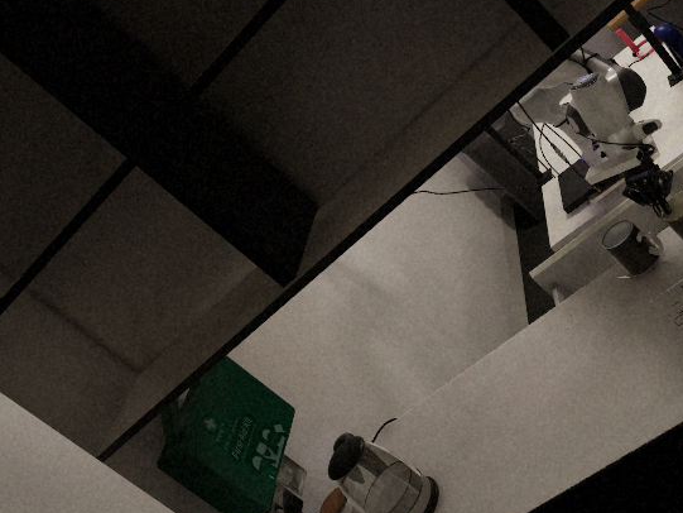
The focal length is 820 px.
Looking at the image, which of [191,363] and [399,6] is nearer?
[399,6]

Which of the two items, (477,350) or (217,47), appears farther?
(477,350)

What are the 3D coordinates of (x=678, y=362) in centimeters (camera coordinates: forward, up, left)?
(156.3, -20.4, -65.1)

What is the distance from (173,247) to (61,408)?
1.310 feet

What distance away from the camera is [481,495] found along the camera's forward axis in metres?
1.764

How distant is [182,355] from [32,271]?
367 millimetres

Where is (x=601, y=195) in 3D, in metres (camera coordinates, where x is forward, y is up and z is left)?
(2.535, 0.192, -0.815)

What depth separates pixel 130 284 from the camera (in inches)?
70.69

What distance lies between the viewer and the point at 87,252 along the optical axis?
69.45 inches

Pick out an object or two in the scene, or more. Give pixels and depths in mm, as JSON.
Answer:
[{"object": "glass kettle", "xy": [369, 488], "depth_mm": 1818}, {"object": "brown disc", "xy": [335, 506], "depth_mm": 1945}]

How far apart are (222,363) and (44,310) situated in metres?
0.428

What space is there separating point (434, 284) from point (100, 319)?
1.823m

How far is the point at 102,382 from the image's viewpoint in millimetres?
1812

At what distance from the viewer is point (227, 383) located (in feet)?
6.422

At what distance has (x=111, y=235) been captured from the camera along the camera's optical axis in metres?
1.741

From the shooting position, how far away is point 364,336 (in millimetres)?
2735

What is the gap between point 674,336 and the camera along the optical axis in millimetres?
1619

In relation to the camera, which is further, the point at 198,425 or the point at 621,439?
the point at 198,425
